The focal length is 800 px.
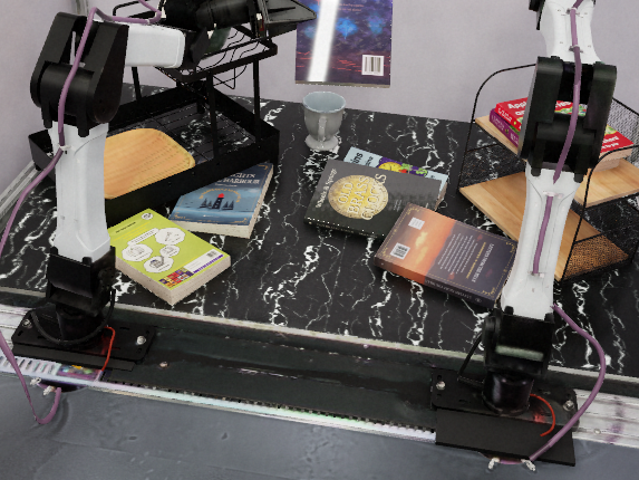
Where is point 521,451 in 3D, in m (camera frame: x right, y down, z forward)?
(0.263, 0.276, 1.048)

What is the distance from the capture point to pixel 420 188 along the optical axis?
1443mm

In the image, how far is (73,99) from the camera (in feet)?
3.166

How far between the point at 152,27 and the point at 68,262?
34.6 centimetres

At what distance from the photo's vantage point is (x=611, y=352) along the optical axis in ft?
3.979

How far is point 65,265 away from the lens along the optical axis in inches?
42.60

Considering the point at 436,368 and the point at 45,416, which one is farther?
the point at 436,368

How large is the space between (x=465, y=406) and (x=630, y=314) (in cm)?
36.7

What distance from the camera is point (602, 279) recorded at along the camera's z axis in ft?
4.416

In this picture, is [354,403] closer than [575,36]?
No

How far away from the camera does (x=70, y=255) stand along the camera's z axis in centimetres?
107.6

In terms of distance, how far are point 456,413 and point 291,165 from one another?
0.662 meters

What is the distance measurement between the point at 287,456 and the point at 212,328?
269 millimetres

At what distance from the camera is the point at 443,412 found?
1.092 metres

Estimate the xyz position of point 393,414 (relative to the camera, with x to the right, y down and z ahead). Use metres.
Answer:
(0.100, 0.237, 1.088)

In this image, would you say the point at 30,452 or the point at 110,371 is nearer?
the point at 30,452

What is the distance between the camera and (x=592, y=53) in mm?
963

